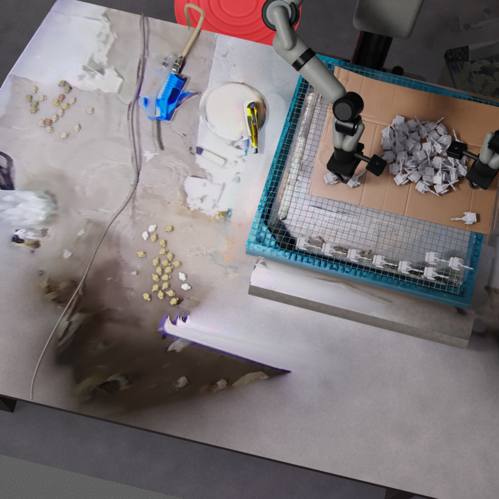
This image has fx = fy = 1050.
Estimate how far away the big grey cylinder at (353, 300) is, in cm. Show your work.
Real size ~ 58.3 cm
Edge pixels: (251, 275), (471, 330)
Size in pixels = sqrt((471 - 251)**2 + (330 - 275)**2) = 227 px
Distance = focal length * real size / size in pixels = 1050 * 58.3 / 227 = 269.7 cm
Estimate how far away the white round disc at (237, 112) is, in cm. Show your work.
Real size ~ 17.6 cm
Edge pixels: (204, 112), (266, 112)
Size in pixels = 266 - 204 = 62 px
Distance = focal length * real size / size in pixels = 1050 * 17.6 / 62 = 298.1 cm
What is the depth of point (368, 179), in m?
2.87
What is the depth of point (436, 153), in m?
2.88
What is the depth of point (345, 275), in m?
2.80
